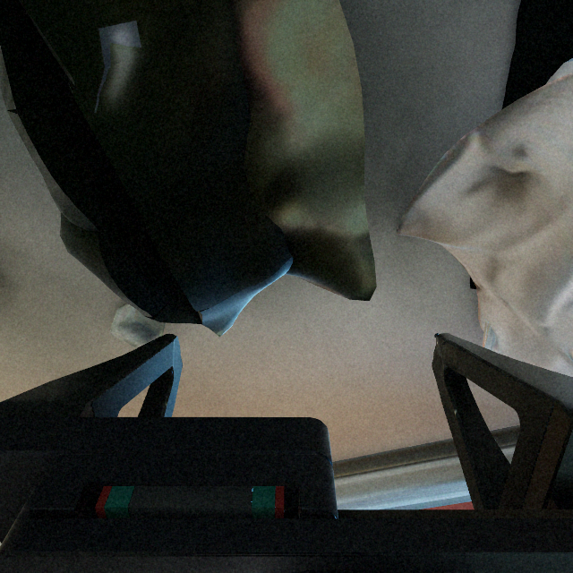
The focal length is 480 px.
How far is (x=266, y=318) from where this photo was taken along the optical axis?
1.736 ft

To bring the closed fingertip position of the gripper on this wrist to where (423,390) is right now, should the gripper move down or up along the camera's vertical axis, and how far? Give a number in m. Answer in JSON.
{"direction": "down", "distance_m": 0.118}

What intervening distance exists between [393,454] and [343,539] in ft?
2.519

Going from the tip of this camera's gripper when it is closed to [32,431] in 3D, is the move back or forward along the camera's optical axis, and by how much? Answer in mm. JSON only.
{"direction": "back", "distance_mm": 84}

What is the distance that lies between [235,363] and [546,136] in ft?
1.365

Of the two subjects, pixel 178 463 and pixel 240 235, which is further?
pixel 240 235

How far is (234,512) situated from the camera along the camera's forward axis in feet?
0.243

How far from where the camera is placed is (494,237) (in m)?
0.346

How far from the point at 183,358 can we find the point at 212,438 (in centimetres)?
51.4

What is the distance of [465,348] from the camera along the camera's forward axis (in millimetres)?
143

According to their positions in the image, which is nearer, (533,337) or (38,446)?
(38,446)

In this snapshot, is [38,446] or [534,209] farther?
[534,209]

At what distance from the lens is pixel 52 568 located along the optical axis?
69 mm

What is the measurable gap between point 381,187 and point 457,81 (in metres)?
0.099

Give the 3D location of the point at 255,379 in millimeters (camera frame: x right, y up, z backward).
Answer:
(-40, -120, -617)

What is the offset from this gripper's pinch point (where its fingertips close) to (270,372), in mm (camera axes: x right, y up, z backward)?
(-27, -86, -435)

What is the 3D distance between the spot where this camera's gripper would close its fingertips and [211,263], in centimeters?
15.6

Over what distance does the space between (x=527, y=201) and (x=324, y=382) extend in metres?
0.371

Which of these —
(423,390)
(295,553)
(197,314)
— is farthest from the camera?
(423,390)

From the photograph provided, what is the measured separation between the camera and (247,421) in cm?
8.9

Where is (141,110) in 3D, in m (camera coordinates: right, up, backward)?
(-0.071, 0.086, -0.235)

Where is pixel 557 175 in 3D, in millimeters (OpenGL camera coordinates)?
(167, 68, -296)

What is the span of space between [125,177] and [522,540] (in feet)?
0.785

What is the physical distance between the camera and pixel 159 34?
0.220 metres

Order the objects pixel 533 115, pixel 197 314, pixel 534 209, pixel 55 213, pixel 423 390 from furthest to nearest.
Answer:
1. pixel 423 390
2. pixel 55 213
3. pixel 197 314
4. pixel 534 209
5. pixel 533 115

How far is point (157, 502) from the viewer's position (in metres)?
0.074

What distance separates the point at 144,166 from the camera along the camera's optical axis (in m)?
0.252
